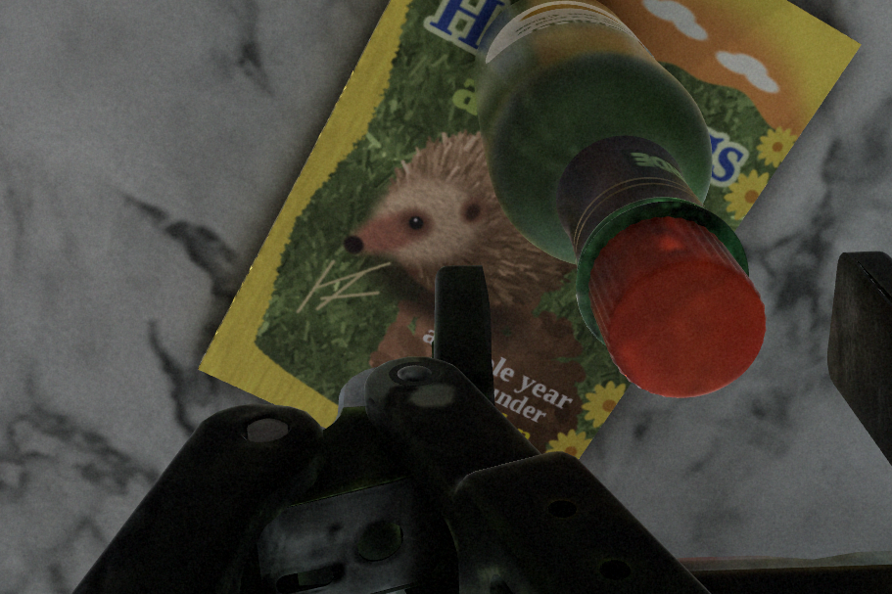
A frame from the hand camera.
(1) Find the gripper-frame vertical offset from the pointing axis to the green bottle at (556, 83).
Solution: 22 millimetres up.
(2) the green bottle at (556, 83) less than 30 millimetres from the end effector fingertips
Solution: No.
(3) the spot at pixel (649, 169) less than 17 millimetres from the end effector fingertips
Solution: No.
